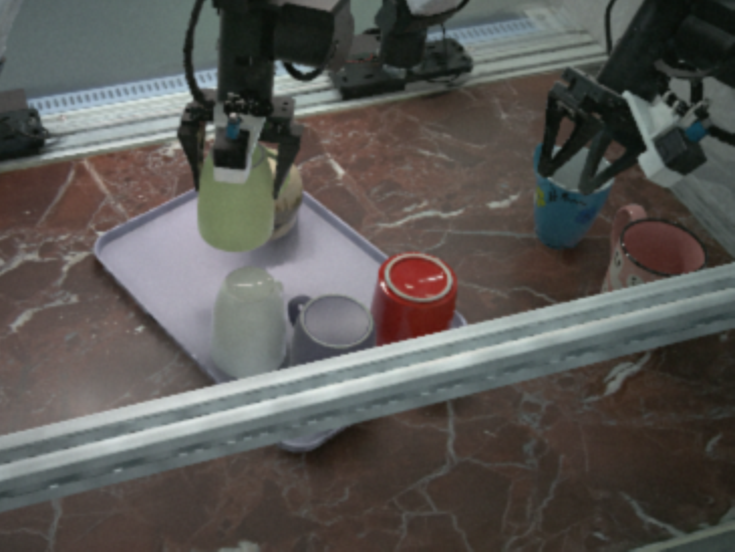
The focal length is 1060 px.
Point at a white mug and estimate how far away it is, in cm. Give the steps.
Location: (252, 305)
Opposite edges: (211, 322), (285, 322)
Size in pixels = 285 - 211 = 74 px
Real size: about 7.6 cm
Depth = focal length * real size / size in pixels = 1060 * 7.6 / 74 = 108.9 cm
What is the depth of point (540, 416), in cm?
108.3
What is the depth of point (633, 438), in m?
1.063
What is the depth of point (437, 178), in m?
1.354
